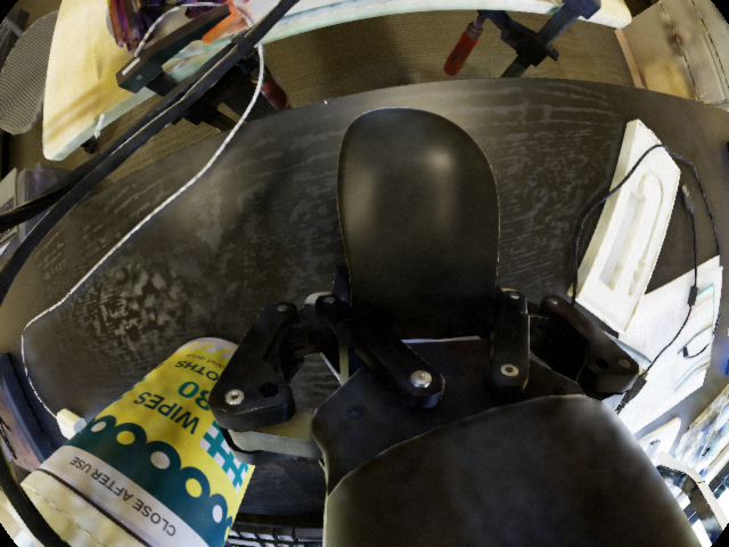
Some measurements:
Q: For my depth test, please say which of the white long box at 621,253 and the spot at pixel 73,179 is the farther object.
(1) the white long box at 621,253
(2) the spot at pixel 73,179
A: (1) the white long box at 621,253
Q: Give the depth of the spot at pixel 328,10 relative to the camera.
(1) 36.0 centimeters
(2) 16.9 centimeters
(3) 3.8 centimeters
(4) 8.0 centimeters
A: (2) 16.9 centimeters
Q: So is the spot at pixel 530,465 further from the camera than 2 centimeters, would you say?
(1) No
(2) Yes
A: (2) Yes
